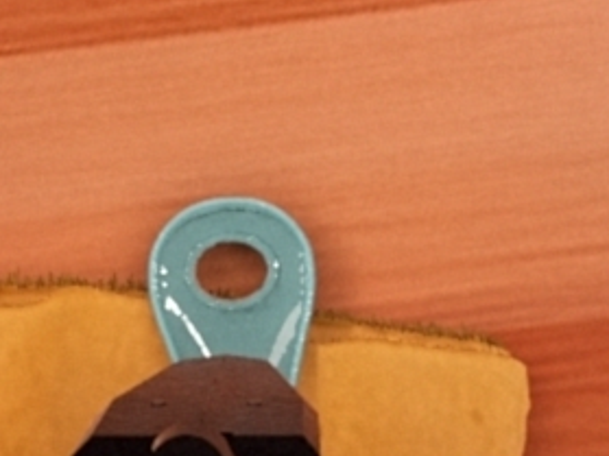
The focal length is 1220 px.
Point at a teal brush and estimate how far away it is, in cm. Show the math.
Position in the image: (217, 330)
Opposite edges: (148, 267), (313, 301)
Apparent size = sqrt((313 - 148)^2 + (301 - 267)^2) = 168 px
Real size ≈ 3.0 cm
Distance from the camera = focal length * real size / apparent size = 1220 * 3.0 / 168 = 21.8 cm
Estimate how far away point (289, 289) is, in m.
0.221
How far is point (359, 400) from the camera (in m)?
0.223
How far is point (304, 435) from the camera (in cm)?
13.8
